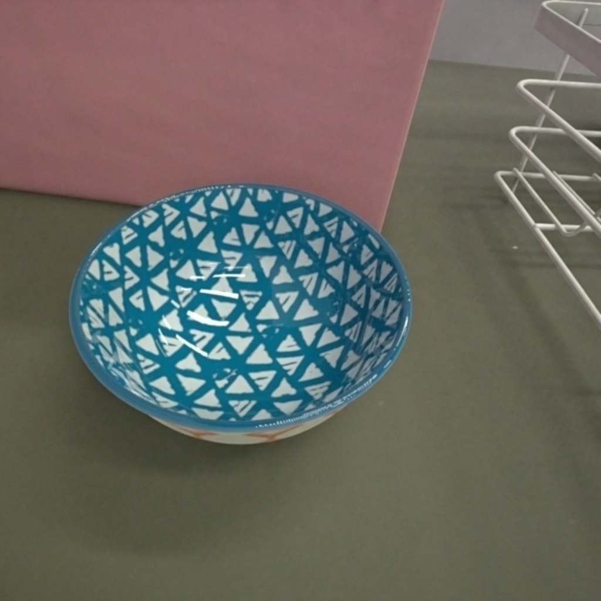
**Question:** I'd like the distance from the camera to the white wire dish rack seen at 549,23.
Options: 8.0 inches | 16.2 inches
**Answer:** 8.0 inches

**Question:** What's the depth to the rice bowl seen at 153,313?
Options: 4.2 inches | 2.6 inches | 11.1 inches | 6.9 inches
**Answer:** 6.9 inches

**Question:** Distance, the point at 442,533 to the rice bowl seen at 153,313?
Options: 2.8 inches | 1.4 inches | 5.5 inches | 0.7 inches
**Answer:** 5.5 inches

**Question:** Compared with the point at 536,95, is the point at 297,358 closer to the camera?
Options: Yes | No
**Answer:** Yes

